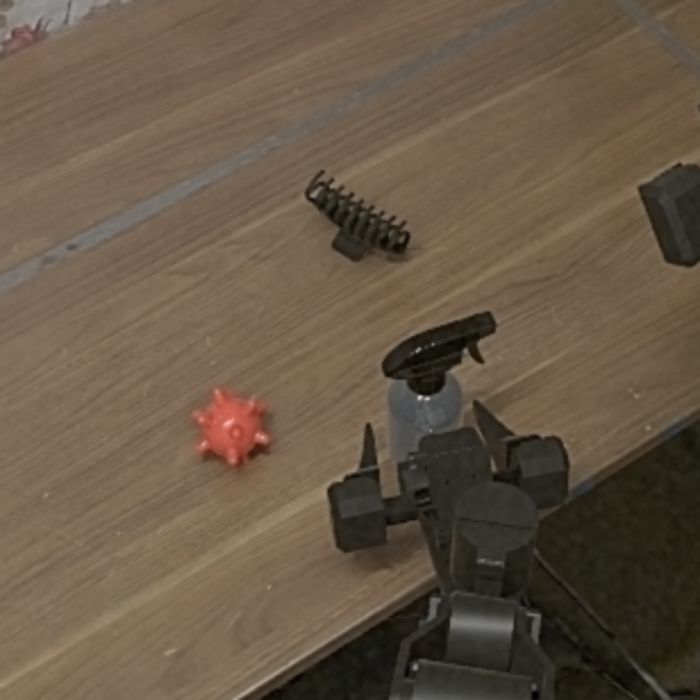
Q: How far back from the lens is the black hair clip at (353, 237)?
a. 2.09 m
b. 0.86 m
c. 1.34 m
A: c.
Q: How far back from the lens is the red spiky ball at (235, 435)?
a. 0.75 m
b. 1.19 m
A: b.
Q: How far back from the lens is the surface at (573, 310)?
a. 0.70 m
b. 4.68 m
c. 1.31 m
d. 2.48 m
A: c.
